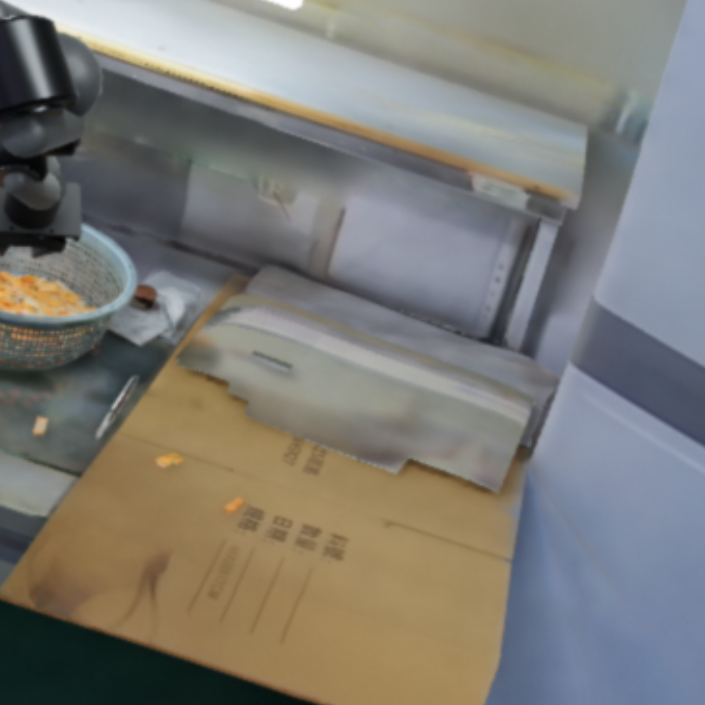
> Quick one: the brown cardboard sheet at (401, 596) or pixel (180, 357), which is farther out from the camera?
Pixel (180, 357)
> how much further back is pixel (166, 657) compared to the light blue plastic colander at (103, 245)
0.63 m
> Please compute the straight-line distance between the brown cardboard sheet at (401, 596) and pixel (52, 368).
0.50 m
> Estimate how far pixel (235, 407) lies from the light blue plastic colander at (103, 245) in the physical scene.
0.28 m
